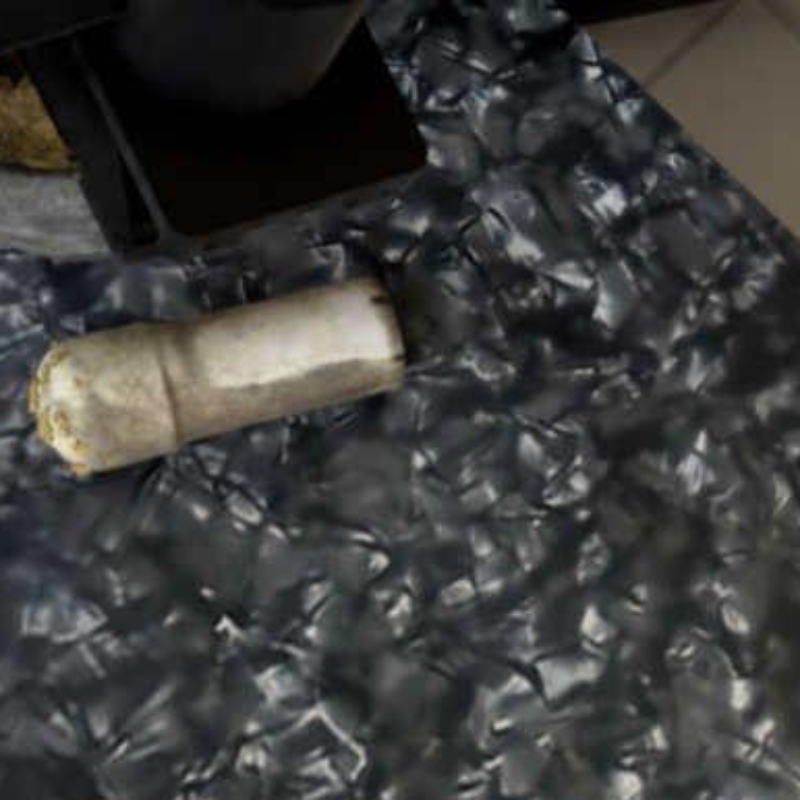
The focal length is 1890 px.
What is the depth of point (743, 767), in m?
0.59
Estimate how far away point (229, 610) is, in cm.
56.1
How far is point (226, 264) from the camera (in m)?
0.58
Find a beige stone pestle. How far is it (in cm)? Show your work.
Pixel: (353, 353)
Opposite edges: (35, 414), (399, 336)
Size in the image = sqrt((399 - 35)**2 + (414 - 336)**2) = 372 px
True size ~ 10.5 cm
Distance = focal length * true size / size in the image = 1890 * 10.5 / 372 = 53.3 cm
